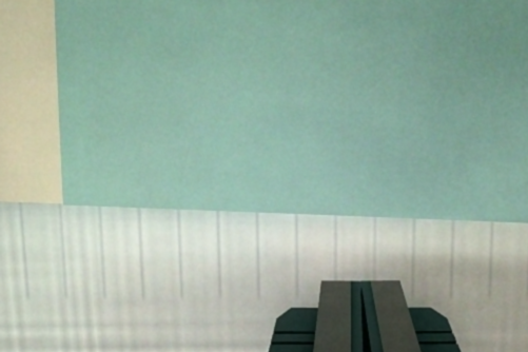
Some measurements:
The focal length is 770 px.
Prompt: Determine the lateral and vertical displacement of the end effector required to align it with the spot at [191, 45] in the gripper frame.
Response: left: 3.2 centimeters, up: 4.8 centimeters

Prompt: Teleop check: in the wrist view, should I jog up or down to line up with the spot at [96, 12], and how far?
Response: up: 5.5 centimeters

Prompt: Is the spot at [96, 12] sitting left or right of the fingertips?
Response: left

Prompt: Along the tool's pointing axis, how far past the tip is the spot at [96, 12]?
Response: roughly 3.2 centimeters

